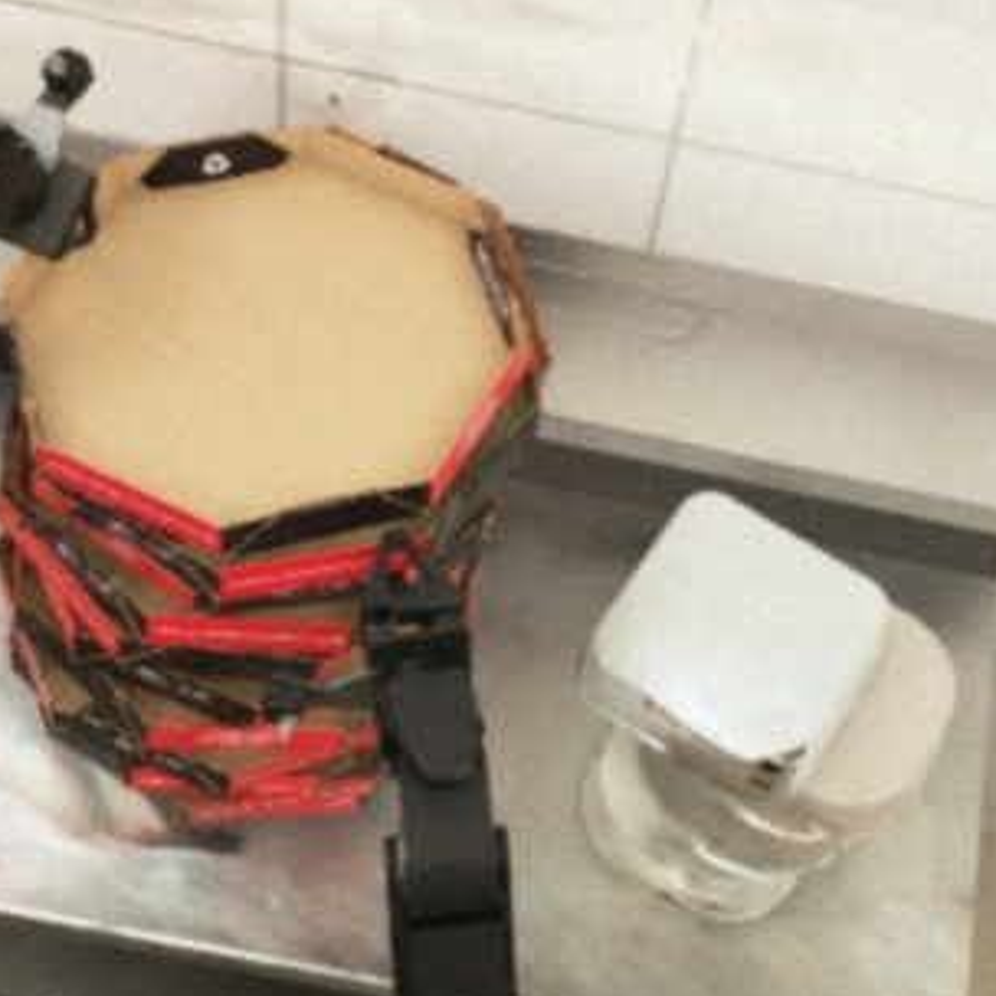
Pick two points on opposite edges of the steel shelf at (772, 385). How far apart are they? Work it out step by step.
Physical span ≈ 18.7 cm
Edges: (752, 481), (794, 282)
Span in the image = √((794 − 752)² + (481 − 282)²) = 203 px
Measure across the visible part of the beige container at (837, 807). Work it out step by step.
Physical span ≈ 18.9 cm
Edges: (812, 841), (938, 642)
Span in the image = √((938 − 812)² + (841 − 642)²) = 236 px
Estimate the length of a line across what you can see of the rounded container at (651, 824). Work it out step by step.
Physical span ≈ 18.9 cm
Edges: (587, 770), (759, 917)
Span in the image = √((759 − 587)² + (917 − 770)²) = 226 px
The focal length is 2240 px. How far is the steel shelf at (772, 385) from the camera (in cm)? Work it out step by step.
Depth = focal length × physical span / span in the image = 2240 × 18.7 / 203 = 206.3 cm
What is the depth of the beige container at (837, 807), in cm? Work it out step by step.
Depth = focal length × physical span / span in the image = 2240 × 18.9 / 236 = 179.4 cm
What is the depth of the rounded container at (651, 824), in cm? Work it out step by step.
Depth = focal length × physical span / span in the image = 2240 × 18.9 / 226 = 187.3 cm
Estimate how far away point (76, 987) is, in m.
2.387
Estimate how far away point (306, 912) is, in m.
1.827
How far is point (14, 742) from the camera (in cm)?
187.9
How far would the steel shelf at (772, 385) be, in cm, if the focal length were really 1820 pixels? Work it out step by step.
Depth = focal length × physical span / span in the image = 1820 × 18.7 / 203 = 167.7 cm
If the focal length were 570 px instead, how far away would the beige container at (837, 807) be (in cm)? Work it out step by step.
Depth = focal length × physical span / span in the image = 570 × 18.9 / 236 = 45.6 cm
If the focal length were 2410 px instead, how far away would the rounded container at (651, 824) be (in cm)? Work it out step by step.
Depth = focal length × physical span / span in the image = 2410 × 18.9 / 226 = 201.5 cm
